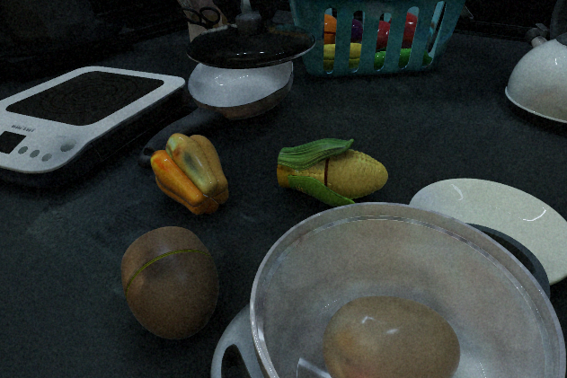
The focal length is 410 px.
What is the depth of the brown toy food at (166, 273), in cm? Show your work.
True size ~ 5.6 cm
Edges: (146, 233), (196, 333)
Size in pixels = sqrt((196 - 146)**2 + (333 - 233)**2) = 112 px
Depth = focal length * true size / size in pixels = 410 * 5.6 / 112 = 20.5 cm
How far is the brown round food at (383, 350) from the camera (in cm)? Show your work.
True size ~ 5.8 cm
Edges: (321, 350), (460, 350)
Size in pixels = 460 - 321 = 139 px
Depth = focal length * true size / size in pixels = 410 * 5.8 / 139 = 17.1 cm
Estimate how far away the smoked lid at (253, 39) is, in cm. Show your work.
True size ~ 11.5 cm
Edges: (187, 46), (312, 34)
Size in pixels = sqrt((312 - 187)**2 + (46 - 34)**2) = 126 px
Depth = focal length * true size / size in pixels = 410 * 11.5 / 126 = 37.4 cm
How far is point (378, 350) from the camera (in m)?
0.160
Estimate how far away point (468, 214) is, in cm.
28.6
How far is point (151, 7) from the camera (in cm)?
89.9
